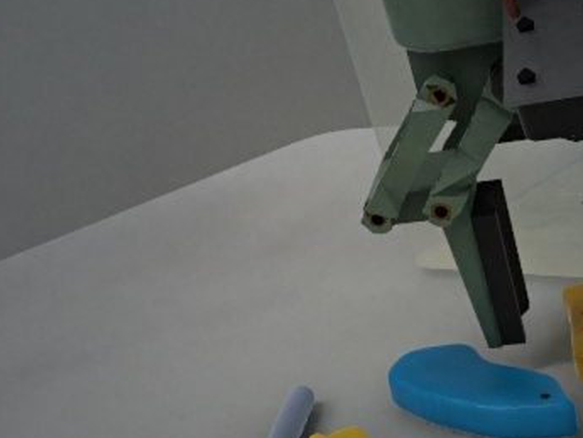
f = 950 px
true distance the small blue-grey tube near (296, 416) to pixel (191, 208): 383 millimeters.
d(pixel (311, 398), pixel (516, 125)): 115 millimeters.
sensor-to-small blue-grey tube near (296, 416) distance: 298 millimeters.
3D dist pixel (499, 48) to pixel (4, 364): 291 millimeters.
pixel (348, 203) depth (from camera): 575 millimeters.
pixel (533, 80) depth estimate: 208 millimeters.
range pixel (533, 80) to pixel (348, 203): 369 millimeters.
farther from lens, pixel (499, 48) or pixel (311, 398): Pixel (311, 398).
